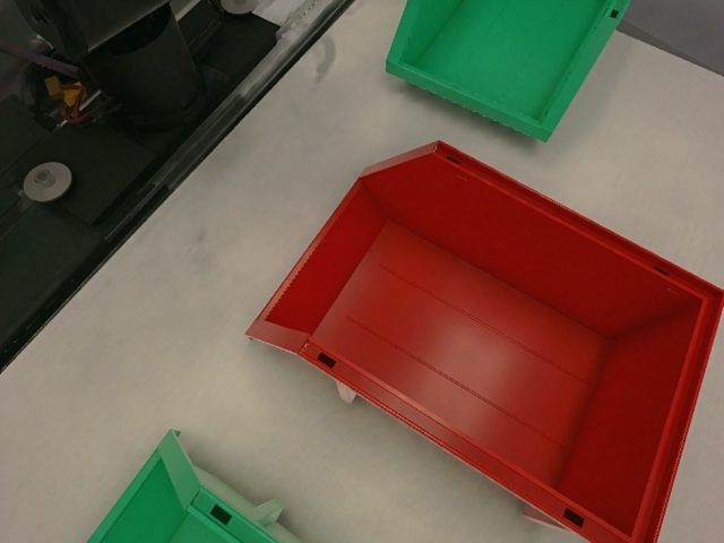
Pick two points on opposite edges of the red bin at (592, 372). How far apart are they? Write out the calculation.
Real size ≈ 19.1 cm
Edges: (313, 239), (686, 436)
Size in pixels = √((686 − 313)² + (436 − 239)²) = 422 px
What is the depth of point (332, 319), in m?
0.260
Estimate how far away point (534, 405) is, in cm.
24.5
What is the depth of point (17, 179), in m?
0.295
